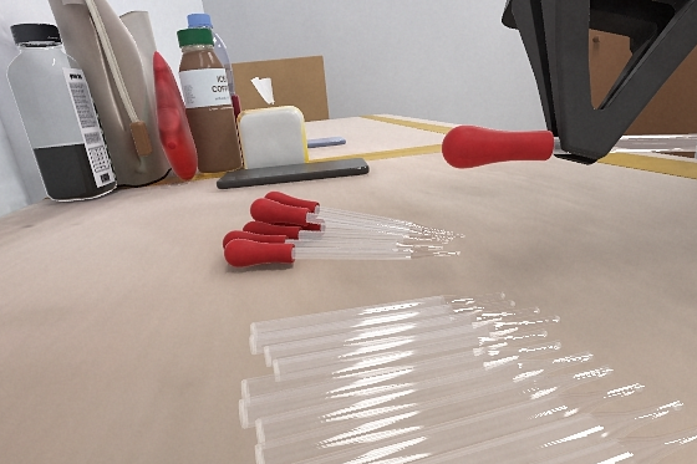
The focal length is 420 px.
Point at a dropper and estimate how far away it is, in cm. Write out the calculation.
Location: (518, 147)
Edge pixels: (441, 147), (561, 147)
Apparent size = 561 - 441 = 120 px
Actual size ≈ 4.1 cm
Distance from the camera = focal length × actual size / apparent size = 420 × 4.1 / 120 = 14.3 cm
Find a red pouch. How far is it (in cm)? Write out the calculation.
Location: (169, 121)
Edge pixels: (154, 52), (186, 180)
Apparent size = √((186 - 154)² + (180 - 52)²) = 132 px
Actual size ≈ 16.3 cm
Distance from the camera = focal length × actual size / apparent size = 420 × 16.3 / 132 = 51.9 cm
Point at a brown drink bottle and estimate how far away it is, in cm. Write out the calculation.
Location: (194, 76)
Edge pixels: (197, 45), (220, 172)
Apparent size = √((220 - 197)² + (172 - 45)²) = 129 px
Actual size ≈ 15.4 cm
Distance from the camera = focal length × actual size / apparent size = 420 × 15.4 / 129 = 50.1 cm
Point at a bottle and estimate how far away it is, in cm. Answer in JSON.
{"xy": [61, 93], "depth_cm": 42.5}
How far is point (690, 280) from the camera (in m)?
0.168
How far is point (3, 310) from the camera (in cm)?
20.4
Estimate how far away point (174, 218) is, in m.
0.347
